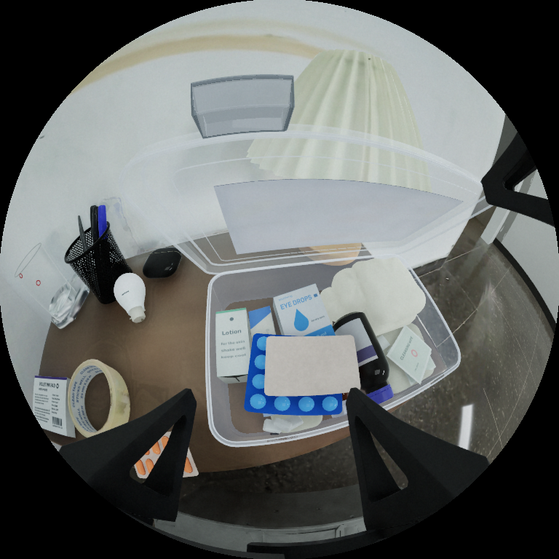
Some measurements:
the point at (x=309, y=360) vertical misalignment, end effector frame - down by 13 mm
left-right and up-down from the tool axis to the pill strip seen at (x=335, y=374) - right by 48 mm, then down by 20 mm
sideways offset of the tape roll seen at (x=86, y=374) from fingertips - left by 224 mm
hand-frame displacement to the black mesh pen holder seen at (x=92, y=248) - left by 223 mm, then up by 76 mm, then forward by 96 mm
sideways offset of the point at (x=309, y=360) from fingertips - right by 28 mm
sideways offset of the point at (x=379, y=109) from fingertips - right by 80 mm
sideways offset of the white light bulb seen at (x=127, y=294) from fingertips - left by 175 mm
